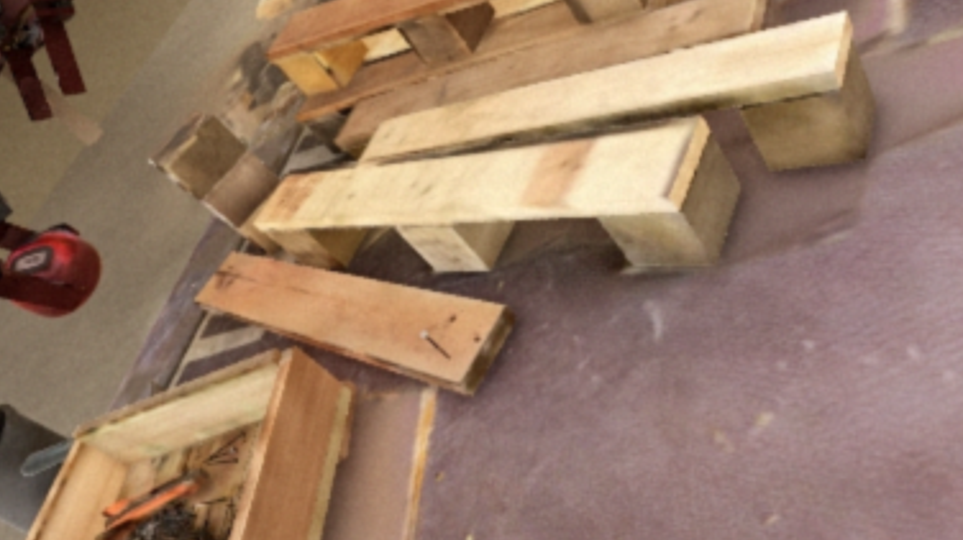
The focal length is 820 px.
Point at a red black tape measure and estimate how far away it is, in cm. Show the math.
Position in the image: (29, 254)
Edges: (26, 238), (96, 283)
Span in the image = √((96 - 26)² + (283 - 238)²) = 83 px
Actual span ≈ 7.3 cm
Distance from the camera = focal length · actual span / span in the image = 820 · 7.3 / 83 = 72.1 cm
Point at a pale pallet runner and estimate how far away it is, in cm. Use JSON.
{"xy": [802, 111], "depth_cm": 64.3}
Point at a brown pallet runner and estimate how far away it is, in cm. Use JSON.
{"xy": [541, 29], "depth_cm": 94.2}
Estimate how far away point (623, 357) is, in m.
0.669
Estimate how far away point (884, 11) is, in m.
0.763
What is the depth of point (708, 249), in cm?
66.5
